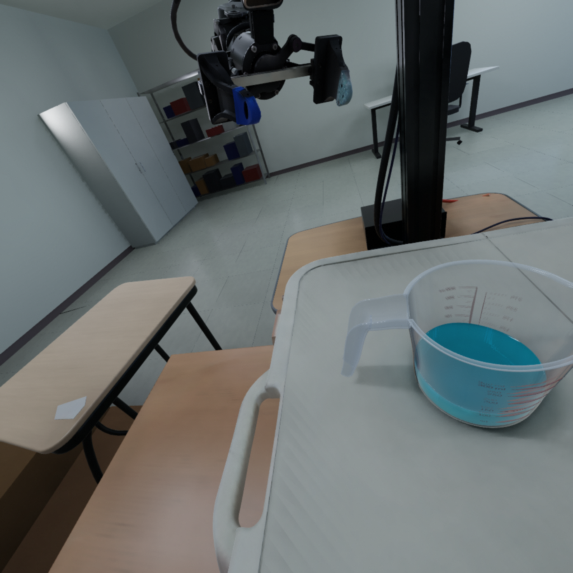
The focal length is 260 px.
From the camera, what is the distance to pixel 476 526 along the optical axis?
0.143 metres

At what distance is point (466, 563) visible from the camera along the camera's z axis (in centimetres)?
13.4

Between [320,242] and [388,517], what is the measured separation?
802 millimetres

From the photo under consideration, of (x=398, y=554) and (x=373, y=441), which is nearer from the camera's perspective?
(x=398, y=554)

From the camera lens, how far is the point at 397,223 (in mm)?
708

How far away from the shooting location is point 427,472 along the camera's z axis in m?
0.167

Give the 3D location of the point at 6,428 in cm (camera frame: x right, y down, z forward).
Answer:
(-71.3, 36.2, 65.4)

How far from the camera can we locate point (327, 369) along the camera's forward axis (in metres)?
0.248

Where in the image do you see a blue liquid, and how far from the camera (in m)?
[476, 369], 0.134 m

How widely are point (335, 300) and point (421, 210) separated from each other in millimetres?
312

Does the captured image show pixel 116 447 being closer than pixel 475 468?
No

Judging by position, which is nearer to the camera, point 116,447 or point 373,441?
point 373,441

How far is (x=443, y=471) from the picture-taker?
0.543 ft

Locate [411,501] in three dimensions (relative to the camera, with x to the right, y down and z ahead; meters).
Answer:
(0.077, 0.133, 0.159)

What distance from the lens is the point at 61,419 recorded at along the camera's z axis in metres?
0.625

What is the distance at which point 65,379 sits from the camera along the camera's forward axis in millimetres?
746

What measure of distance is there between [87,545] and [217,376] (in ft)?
0.984

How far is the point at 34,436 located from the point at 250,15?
914 mm
